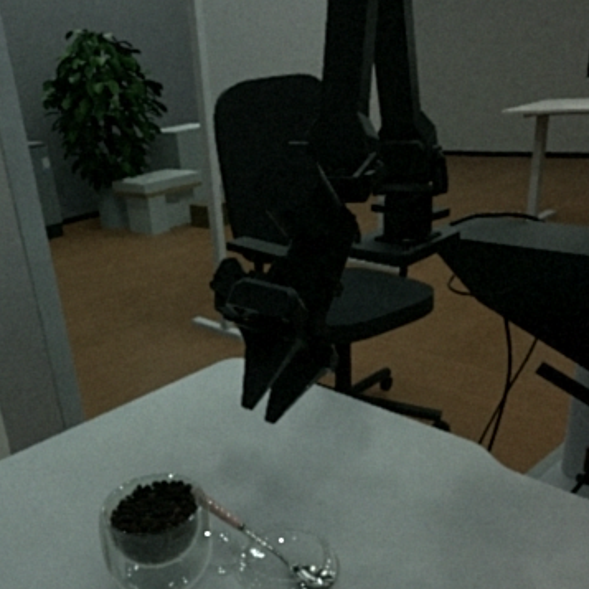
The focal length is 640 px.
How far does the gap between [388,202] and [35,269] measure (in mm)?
1171

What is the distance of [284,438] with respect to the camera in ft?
2.479

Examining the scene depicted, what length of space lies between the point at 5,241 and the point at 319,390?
3.714ft

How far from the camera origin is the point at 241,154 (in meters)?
2.010

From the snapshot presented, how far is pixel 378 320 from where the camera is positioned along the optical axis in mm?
1847

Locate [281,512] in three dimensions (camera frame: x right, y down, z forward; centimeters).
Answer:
(-1.3, 21.6, 62.3)

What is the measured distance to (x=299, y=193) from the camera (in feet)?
1.778

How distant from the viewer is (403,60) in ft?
2.494

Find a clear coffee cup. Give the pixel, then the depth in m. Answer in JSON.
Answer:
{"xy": [137, 574], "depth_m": 0.480}

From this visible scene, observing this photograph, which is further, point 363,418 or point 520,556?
point 363,418

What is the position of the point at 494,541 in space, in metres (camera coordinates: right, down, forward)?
(0.175, 0.220, 0.579)

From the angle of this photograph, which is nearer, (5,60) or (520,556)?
(520,556)

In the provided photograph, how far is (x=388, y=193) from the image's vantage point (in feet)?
2.887

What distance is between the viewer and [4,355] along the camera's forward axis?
1.672 metres

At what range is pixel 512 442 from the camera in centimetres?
208.2

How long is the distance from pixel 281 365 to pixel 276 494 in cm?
17.8

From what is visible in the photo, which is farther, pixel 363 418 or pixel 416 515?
pixel 363 418

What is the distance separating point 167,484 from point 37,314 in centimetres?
133.8
